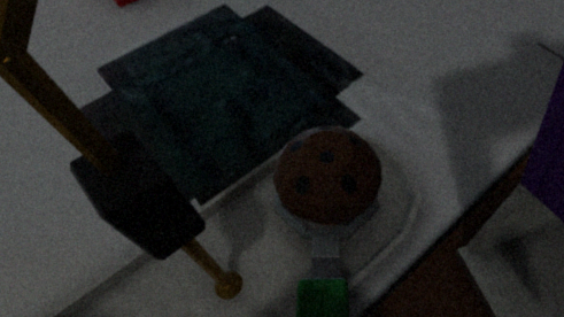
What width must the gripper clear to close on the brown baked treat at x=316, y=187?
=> 4.4 cm
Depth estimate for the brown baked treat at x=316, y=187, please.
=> 14.3 cm
